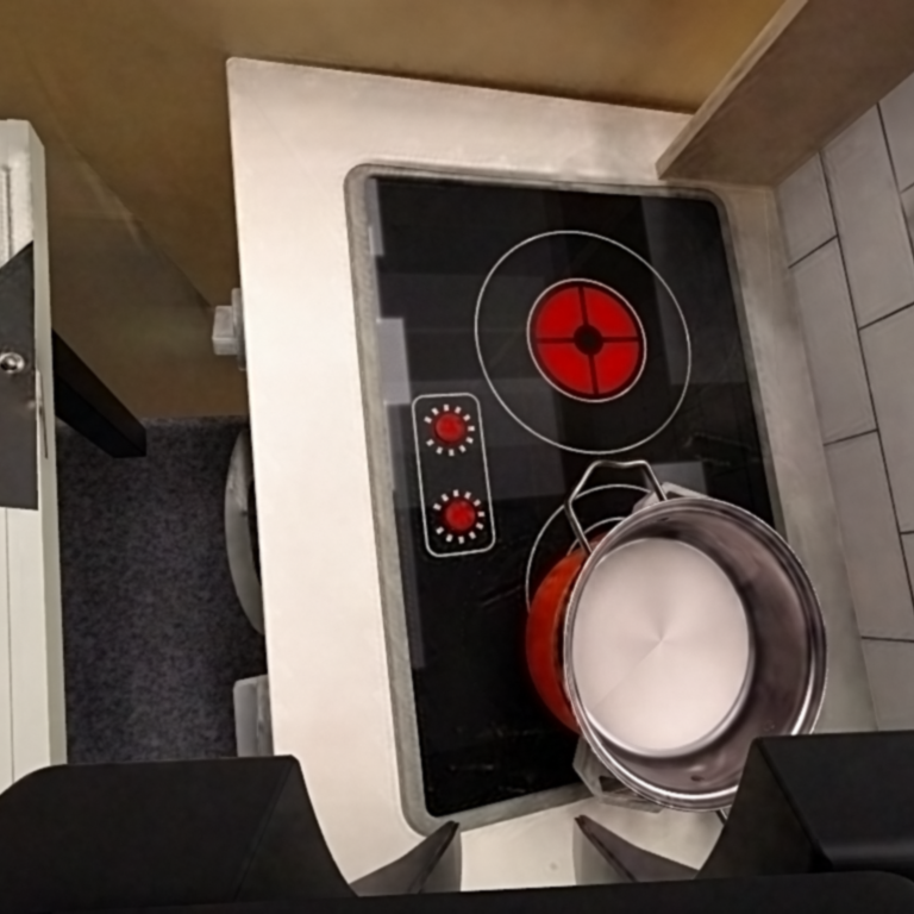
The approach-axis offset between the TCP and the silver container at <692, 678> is 89 millimeters.
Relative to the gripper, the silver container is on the right.
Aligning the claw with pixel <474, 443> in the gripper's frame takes 13 millimeters to the left and 32 millimeters up.
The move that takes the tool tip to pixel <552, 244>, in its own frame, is 23 millimeters to the right, 105 millimeters up and 216 millimeters forward.
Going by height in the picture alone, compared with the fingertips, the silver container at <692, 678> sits higher.
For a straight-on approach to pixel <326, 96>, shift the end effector 74 millimeters to the left and 165 millimeters up.
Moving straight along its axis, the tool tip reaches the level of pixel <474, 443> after 156 millimeters.
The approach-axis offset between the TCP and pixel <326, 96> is 226 millimeters.
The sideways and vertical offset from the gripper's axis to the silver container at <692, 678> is 65 millimeters to the right and 35 millimeters down.
